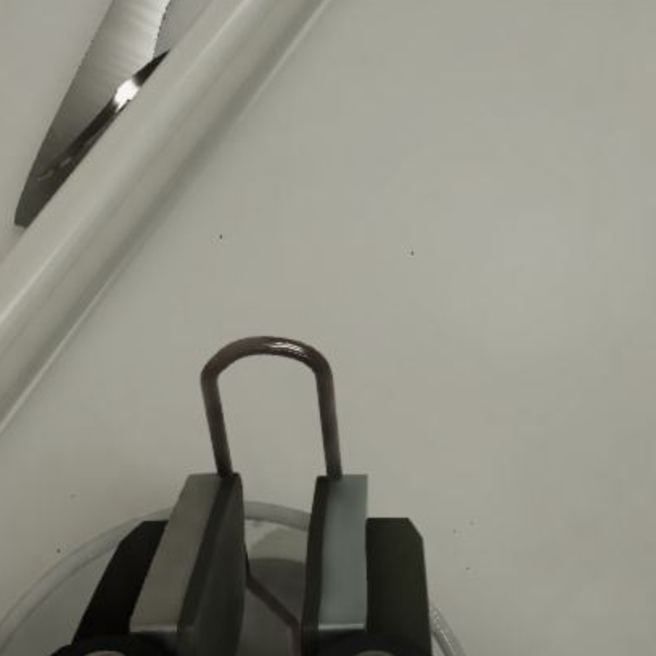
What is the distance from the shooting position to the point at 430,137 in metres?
0.284

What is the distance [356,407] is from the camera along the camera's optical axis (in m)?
0.263

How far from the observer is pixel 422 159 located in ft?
0.925

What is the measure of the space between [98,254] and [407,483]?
9.8 centimetres

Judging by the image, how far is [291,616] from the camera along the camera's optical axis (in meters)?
0.168

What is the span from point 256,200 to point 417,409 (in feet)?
0.238

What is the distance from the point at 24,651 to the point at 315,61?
184mm

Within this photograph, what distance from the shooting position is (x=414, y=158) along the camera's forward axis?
282mm

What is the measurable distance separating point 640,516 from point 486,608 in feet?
0.149

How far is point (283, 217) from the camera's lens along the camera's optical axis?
277mm

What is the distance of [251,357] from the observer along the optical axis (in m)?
0.267

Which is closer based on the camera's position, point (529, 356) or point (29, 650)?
point (29, 650)

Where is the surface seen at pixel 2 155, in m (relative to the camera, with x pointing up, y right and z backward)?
(0.049, -0.092, -0.290)

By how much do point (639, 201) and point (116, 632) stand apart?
210 millimetres

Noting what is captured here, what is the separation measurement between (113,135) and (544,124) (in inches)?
4.71

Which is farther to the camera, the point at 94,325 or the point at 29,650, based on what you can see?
the point at 94,325

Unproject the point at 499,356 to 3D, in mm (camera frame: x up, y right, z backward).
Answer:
(-7, 45, -266)

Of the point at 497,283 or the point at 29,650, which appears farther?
the point at 497,283

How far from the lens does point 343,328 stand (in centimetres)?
26.8

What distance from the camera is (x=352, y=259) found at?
0.274 meters

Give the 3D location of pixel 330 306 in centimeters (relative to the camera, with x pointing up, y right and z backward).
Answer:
(0.6, 0.1, -27.0)
